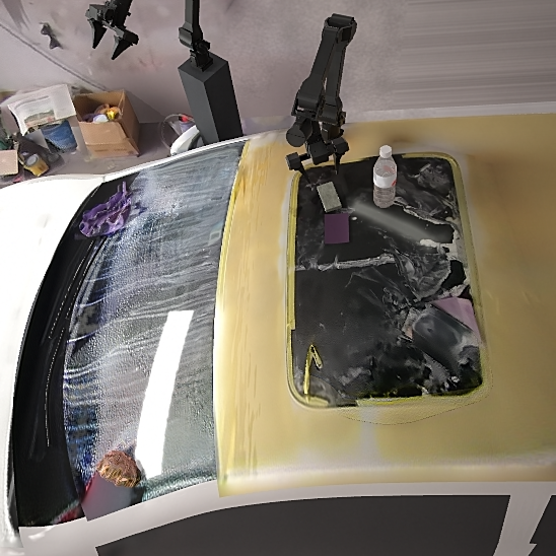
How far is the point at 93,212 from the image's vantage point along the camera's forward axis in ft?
7.293

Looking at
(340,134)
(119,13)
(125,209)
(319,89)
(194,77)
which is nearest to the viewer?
(319,89)

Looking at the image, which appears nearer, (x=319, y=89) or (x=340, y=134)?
(x=319, y=89)

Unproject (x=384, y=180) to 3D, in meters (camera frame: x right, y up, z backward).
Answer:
(0.302, 0.279, -1.458)

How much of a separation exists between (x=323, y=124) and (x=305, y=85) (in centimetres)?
30.1

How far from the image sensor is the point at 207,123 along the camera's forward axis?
2179 millimetres

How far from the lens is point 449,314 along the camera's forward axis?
138.4cm

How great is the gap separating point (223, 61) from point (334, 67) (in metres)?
0.621

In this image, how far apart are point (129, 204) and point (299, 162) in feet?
2.985

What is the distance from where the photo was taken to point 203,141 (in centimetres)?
234.1

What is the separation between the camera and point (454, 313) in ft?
4.540

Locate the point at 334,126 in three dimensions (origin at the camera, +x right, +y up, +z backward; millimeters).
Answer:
(187, 501, -1700)

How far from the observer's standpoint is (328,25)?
1.475 meters

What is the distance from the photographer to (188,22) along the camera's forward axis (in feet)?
6.012

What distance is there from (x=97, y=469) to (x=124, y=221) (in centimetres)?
95.1

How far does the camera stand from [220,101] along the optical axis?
6.869ft

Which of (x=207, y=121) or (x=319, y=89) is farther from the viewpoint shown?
(x=207, y=121)
